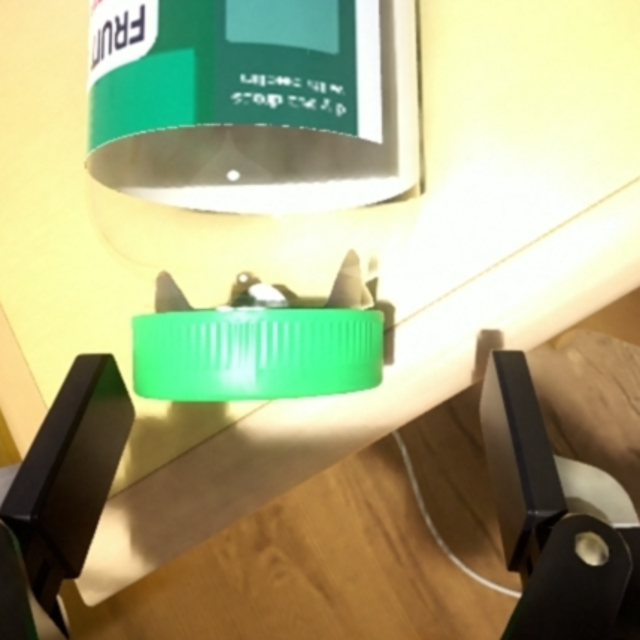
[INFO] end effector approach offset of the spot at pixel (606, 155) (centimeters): 5.8
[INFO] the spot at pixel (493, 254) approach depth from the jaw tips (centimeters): 4.3
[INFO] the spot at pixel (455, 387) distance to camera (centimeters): 18.4
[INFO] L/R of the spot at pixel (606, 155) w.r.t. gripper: right
